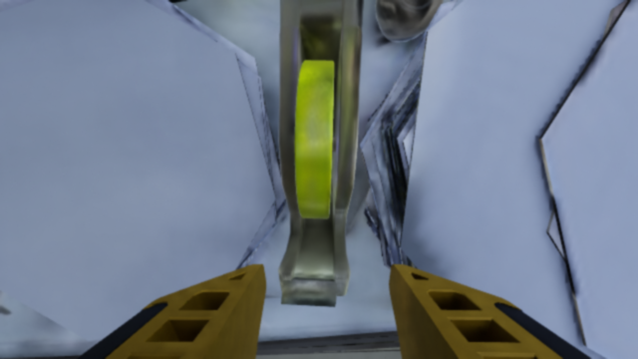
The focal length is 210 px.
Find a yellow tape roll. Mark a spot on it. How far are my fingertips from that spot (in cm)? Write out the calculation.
Where the fingertips would meet: at (327, 271), depth ≈ 9.1 cm
Yellow tape roll: at (313, 152), depth ≈ 12.1 cm
Forward = object depth - fingertip depth = 12.1 - 9.1 = 3.0 cm
Right of the fingertips ≈ -0.7 cm
Down from the fingertips ≈ -5.4 cm
Distance = √(forward² + right² + down²) = √(3.0² + (-0.7)² + (-5.4)²) = 6.2 cm
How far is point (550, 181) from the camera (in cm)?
14.3
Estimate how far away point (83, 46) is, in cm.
21.6
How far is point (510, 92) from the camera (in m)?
0.14
